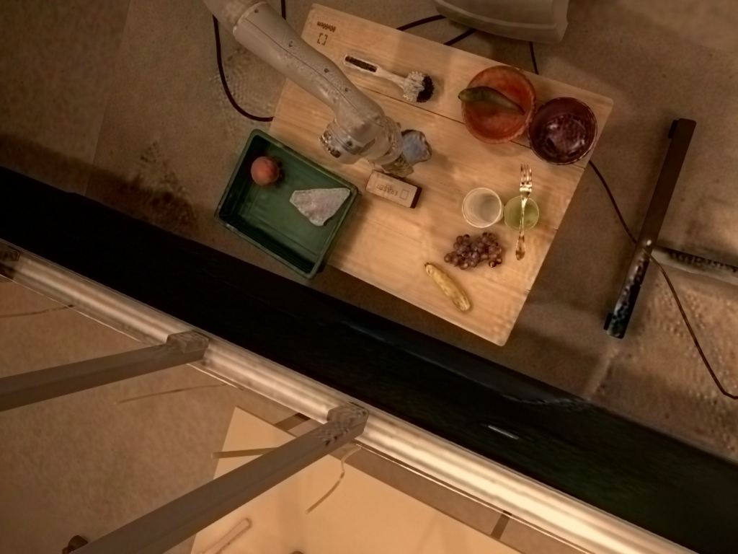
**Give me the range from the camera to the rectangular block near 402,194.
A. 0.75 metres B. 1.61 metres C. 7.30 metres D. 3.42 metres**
B.

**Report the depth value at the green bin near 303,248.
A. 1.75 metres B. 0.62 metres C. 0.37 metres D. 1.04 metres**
A.

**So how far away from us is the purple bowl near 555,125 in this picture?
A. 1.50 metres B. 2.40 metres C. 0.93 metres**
A.

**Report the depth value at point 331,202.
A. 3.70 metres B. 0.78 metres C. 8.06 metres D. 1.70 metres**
D.

